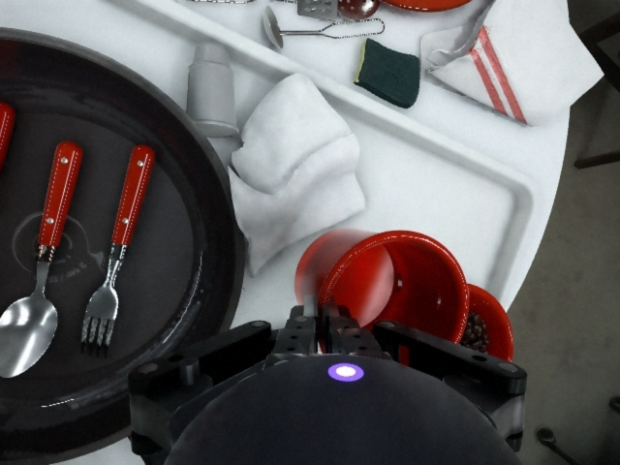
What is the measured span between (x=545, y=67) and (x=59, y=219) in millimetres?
496

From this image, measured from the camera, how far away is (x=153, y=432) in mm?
105

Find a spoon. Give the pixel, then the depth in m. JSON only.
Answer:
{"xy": [27, 342], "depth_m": 0.293}

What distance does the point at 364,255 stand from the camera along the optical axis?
267 mm

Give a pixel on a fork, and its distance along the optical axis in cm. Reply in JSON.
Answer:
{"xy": [131, 205], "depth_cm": 30.1}

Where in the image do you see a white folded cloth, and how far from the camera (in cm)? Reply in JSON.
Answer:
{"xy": [299, 155], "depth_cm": 30.8}

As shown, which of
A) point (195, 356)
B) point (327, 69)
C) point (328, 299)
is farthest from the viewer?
point (327, 69)

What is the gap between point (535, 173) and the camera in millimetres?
439

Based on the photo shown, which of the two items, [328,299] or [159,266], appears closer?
[328,299]

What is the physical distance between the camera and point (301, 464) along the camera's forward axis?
4.0 cm

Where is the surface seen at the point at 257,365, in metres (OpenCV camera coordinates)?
(-0.017, 0.043, 0.116)

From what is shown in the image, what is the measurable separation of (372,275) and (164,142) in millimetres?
210

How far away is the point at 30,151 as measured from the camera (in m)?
0.289

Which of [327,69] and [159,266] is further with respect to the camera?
[327,69]

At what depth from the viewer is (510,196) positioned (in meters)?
0.425

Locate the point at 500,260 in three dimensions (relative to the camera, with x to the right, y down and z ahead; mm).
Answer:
(227, 33, 424)

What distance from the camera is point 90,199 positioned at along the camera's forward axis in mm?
304

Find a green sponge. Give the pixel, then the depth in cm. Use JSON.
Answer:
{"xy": [380, 77], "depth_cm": 35.7}

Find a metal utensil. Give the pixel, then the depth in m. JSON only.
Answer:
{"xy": [360, 13], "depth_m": 0.351}

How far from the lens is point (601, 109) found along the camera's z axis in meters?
1.401

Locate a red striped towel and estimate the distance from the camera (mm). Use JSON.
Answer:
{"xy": [481, 62], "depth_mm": 348}

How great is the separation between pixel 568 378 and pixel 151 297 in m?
1.798

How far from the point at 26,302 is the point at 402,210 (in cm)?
36.0
